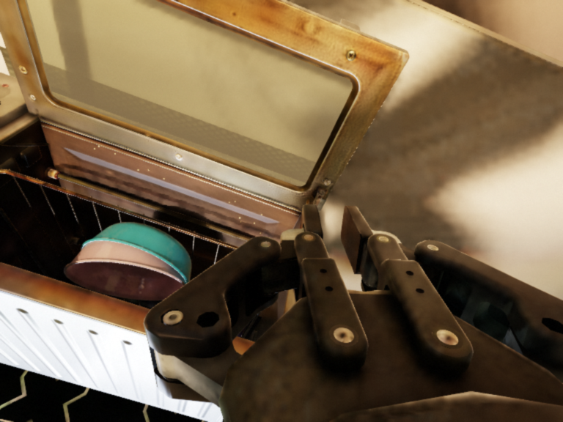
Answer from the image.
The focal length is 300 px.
The camera sees the oven wire rack at <44, 184> at a depth of 29.4 cm.
Of the pair the pale pink bowl at <124, 260> and the spot at <114, 387>, the one farther out is the spot at <114, 387>.
The spot at <347, 253> lies at roughly 15.8 cm from the camera.
